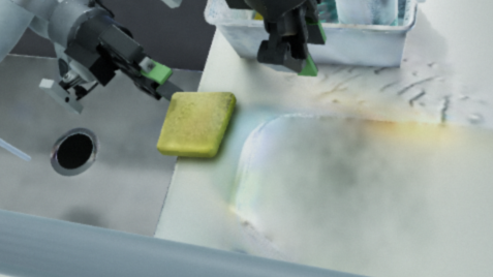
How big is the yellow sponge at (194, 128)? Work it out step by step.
Actual size ~ 9.3 cm
Edge pixels: (186, 155), (206, 92)
Apparent size = sqrt((206 - 186)**2 + (155 - 92)**2) = 66 px
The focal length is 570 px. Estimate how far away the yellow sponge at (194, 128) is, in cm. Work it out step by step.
Depth = focal length * actual size / apparent size = 570 * 9.3 / 66 = 80.3 cm
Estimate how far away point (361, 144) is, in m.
0.731
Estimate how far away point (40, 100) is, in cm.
131.6
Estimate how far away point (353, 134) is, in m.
0.739
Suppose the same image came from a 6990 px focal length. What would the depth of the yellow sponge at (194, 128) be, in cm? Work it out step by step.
Depth = focal length * actual size / apparent size = 6990 * 9.3 / 66 = 985.0 cm
